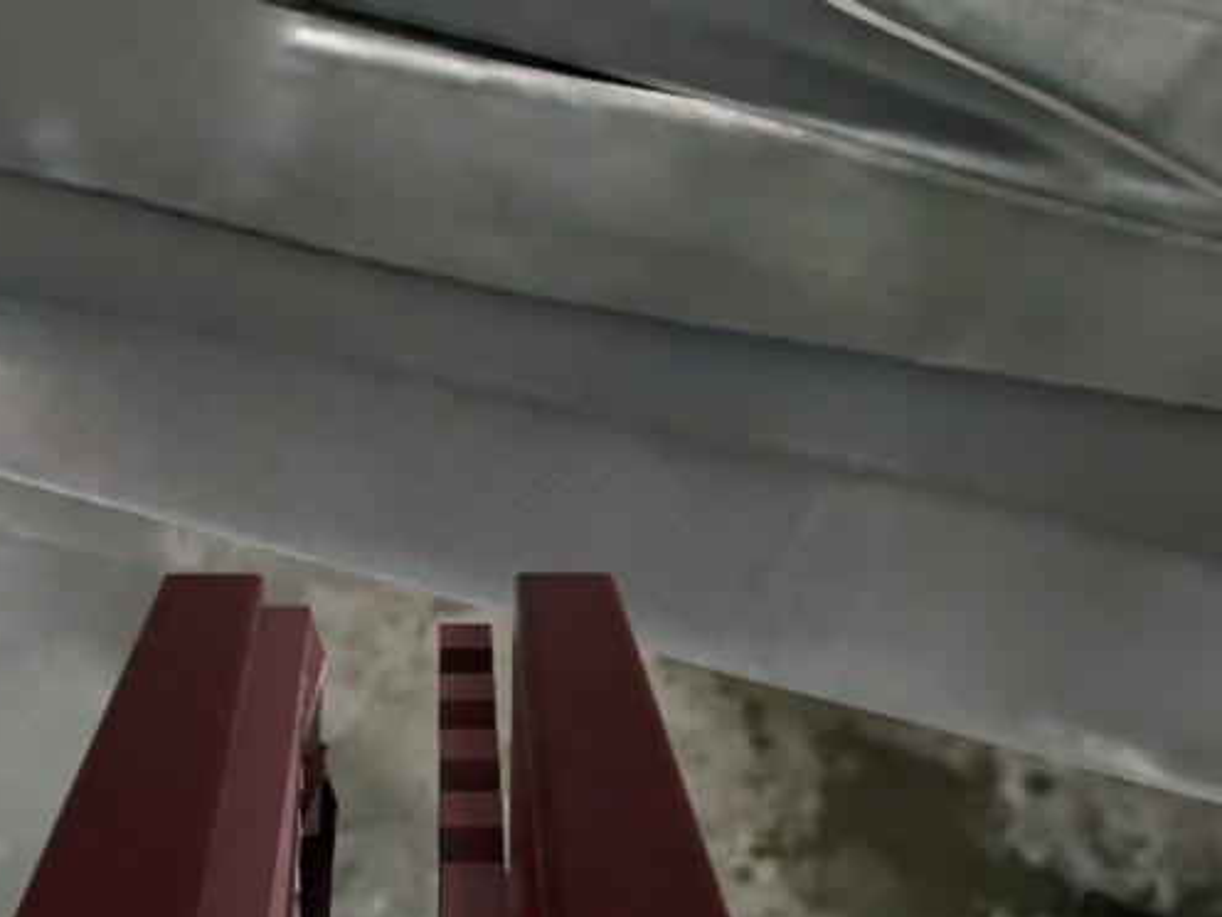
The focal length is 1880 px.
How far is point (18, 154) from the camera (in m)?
0.414
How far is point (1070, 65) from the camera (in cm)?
39.9
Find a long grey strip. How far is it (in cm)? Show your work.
Pixel: (351, 134)
Endpoints: (461, 283), (506, 64)
Size in pixels = sqrt((506 - 461)^2 + (283 - 64)^2) = 224 px
Physical size: about 4.9 cm
Depth = focal length * physical size / size in pixels = 1880 * 4.9 / 224 = 41.1 cm
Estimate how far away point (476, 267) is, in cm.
40.9
